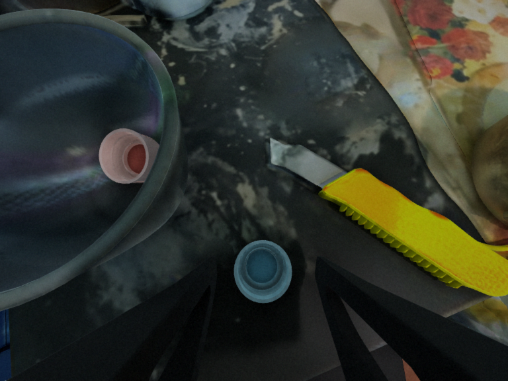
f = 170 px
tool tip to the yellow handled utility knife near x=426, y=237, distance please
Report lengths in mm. Something like 96 mm.
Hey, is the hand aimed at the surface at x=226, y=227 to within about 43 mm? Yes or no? yes
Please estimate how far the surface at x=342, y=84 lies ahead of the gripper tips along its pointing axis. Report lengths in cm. Close to 8.2 cm.
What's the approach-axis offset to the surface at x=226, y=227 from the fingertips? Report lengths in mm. 21 mm along the approach axis.
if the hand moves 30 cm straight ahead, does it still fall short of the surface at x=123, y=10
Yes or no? no
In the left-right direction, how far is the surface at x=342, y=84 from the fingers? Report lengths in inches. 2.6 in to the right, more or less.
